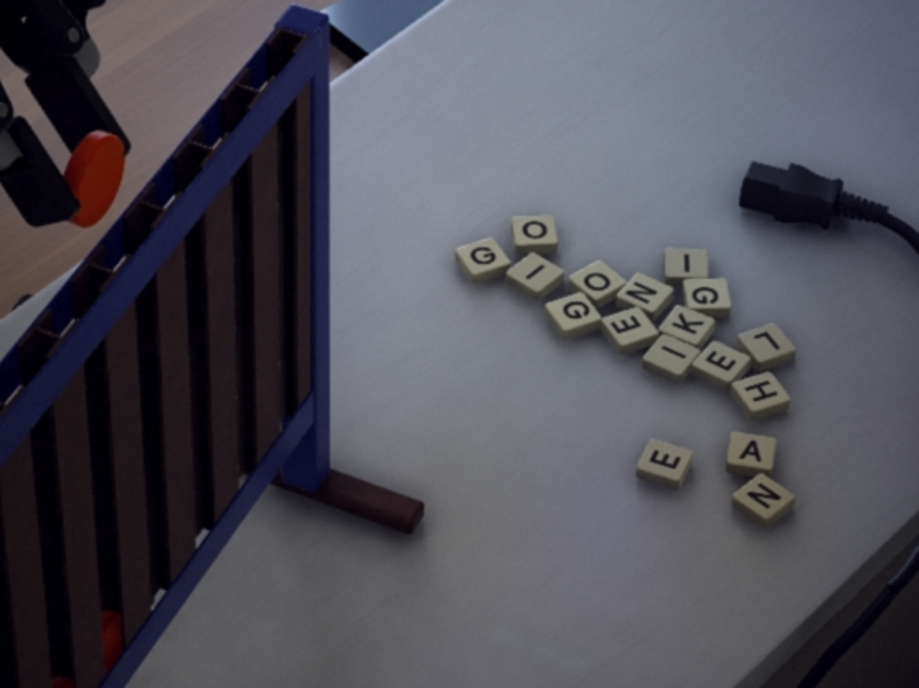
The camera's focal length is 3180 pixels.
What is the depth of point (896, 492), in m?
1.311
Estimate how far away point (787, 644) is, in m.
1.259
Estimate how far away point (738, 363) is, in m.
1.356
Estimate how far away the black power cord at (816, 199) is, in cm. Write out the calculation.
Real span ~ 7.2 cm
Edges: (742, 182), (902, 220)
Span in pixels = sqrt((902 - 742)**2 + (220 - 182)**2) = 164 px
Depth = focal length * real span / span in pixels = 3180 * 7.2 / 164 = 139.6 cm
